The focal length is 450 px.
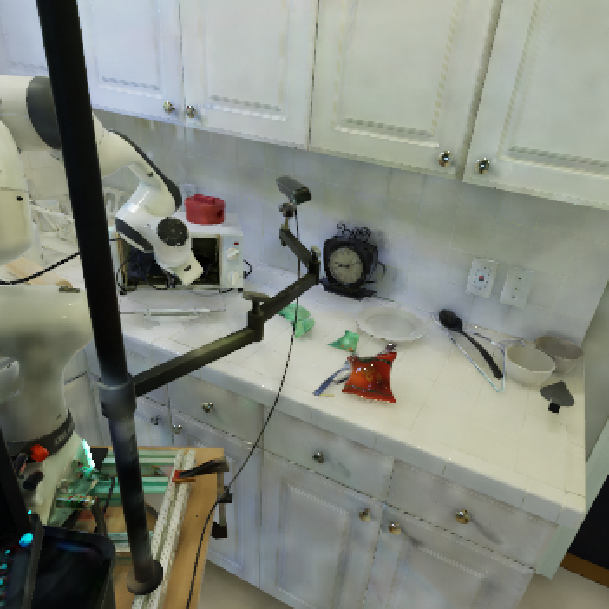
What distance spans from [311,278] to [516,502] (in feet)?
1.934

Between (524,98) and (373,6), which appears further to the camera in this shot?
(373,6)

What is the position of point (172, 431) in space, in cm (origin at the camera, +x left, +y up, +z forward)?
(35.1, -35.5, 128.8)

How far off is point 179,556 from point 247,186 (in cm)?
120.2

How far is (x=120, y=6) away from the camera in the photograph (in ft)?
4.184

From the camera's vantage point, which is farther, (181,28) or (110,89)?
(110,89)

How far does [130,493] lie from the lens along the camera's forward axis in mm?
625

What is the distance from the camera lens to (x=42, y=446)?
2.637 ft

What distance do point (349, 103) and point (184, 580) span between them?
1007mm

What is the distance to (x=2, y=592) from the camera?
510 mm

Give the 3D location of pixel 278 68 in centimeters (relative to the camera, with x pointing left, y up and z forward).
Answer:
(4.9, 54.6, 110.8)

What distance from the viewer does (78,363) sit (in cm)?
139.7

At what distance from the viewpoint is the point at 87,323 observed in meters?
0.758

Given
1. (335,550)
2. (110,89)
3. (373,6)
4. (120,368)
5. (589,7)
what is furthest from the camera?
(110,89)

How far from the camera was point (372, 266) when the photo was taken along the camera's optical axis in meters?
1.453

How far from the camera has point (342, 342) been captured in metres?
1.232

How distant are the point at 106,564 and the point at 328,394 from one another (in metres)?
0.563

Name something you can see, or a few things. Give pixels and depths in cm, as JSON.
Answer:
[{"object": "cabinet door", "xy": [271, 0], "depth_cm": 106.1}]
